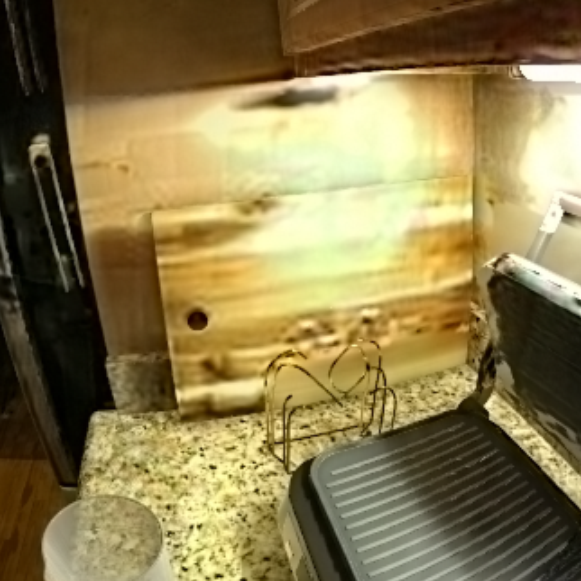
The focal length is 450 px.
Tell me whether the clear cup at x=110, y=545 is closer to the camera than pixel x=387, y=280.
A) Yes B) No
A
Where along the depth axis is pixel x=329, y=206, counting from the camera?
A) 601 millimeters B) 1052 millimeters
A
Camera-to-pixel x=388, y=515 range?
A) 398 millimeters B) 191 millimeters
A
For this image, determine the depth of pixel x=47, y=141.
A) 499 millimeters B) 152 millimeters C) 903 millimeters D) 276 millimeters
A
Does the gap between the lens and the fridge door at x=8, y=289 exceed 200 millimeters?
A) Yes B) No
A
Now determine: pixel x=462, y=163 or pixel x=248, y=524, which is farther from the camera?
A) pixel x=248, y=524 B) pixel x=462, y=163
B
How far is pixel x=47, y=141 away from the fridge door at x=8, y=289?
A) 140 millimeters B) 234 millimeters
B
